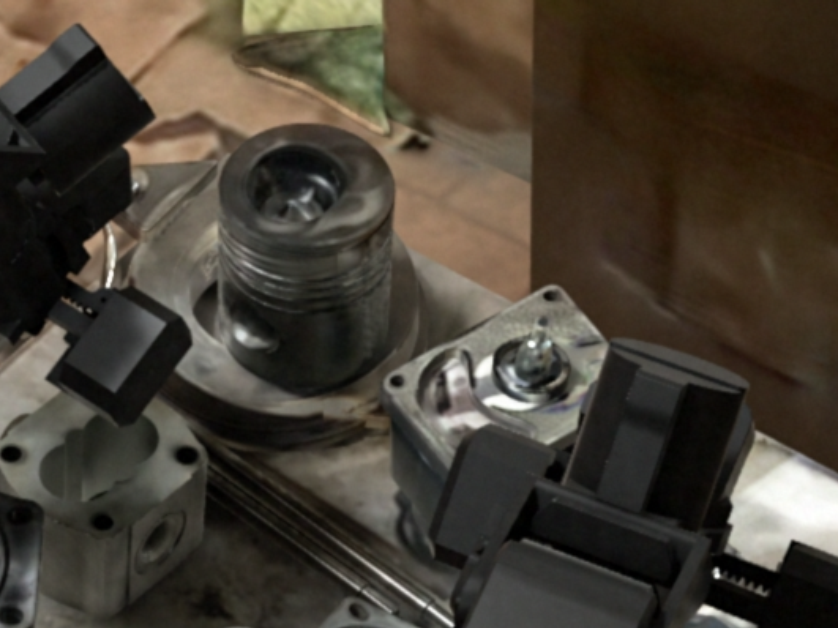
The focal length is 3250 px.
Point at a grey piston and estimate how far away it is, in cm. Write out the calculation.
Location: (289, 194)
Edges: (306, 123), (306, 387)
Size in the image = 387 - 123 = 264 px
Actual size ≈ 14.9 cm
Depth = focal length * actual size / size in the image = 3250 * 14.9 / 264 = 183.4 cm
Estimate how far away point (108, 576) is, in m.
1.743
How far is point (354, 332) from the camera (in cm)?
180.7
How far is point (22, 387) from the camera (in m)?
1.872
